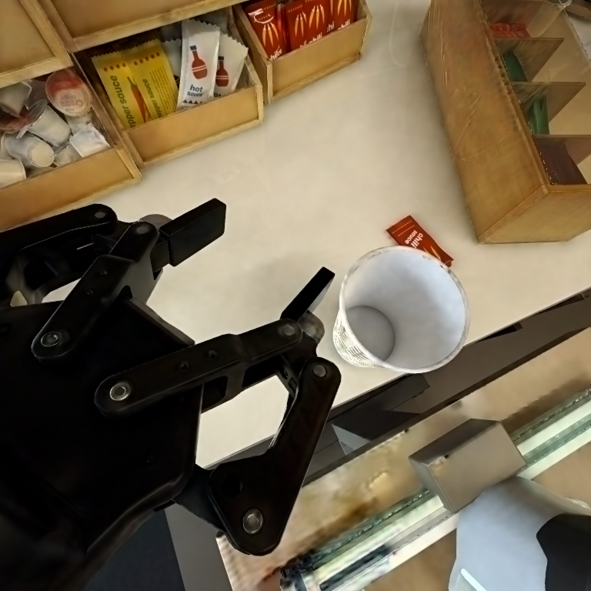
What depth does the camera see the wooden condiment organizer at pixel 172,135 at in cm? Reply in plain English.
The range from the camera to the wooden condiment organizer at pixel 172,135 is 34.5 cm.
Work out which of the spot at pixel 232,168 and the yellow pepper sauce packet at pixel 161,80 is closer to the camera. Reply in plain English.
From the camera's viewpoint, the closer of the spot at pixel 232,168 and the yellow pepper sauce packet at pixel 161,80 is the yellow pepper sauce packet at pixel 161,80.
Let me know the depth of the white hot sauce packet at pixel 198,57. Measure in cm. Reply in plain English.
Looking through the camera, the white hot sauce packet at pixel 198,57 is about 30.3 cm away.
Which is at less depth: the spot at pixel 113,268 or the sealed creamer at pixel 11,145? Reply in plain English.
Of the spot at pixel 113,268 and the sealed creamer at pixel 11,145, the lower depth value goes to the spot at pixel 113,268.
